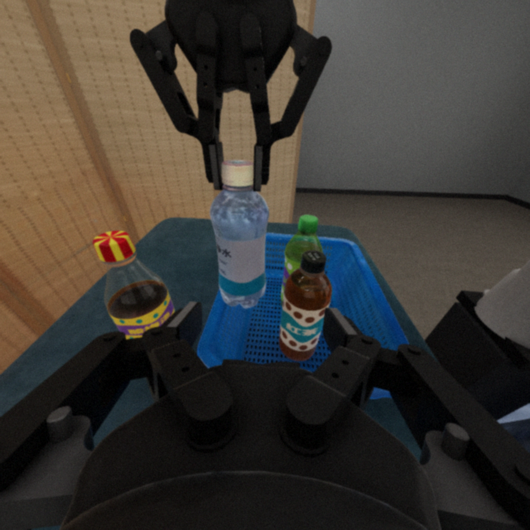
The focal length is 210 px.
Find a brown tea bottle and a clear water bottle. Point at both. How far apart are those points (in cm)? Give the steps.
Brown tea bottle: pixel (299, 309), depth ≈ 27.0 cm
Clear water bottle: pixel (244, 257), depth ≈ 21.7 cm
Difference across the image ≈ 9.2 cm
Depth difference = 27.0 − 21.7 = 5.3 cm
Total distance = √(difference across the image² + depth difference²) = √(9.2² + 5.3²) = 10.6 cm
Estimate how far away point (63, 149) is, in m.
0.80
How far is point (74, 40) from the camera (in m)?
0.72
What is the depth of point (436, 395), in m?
0.07
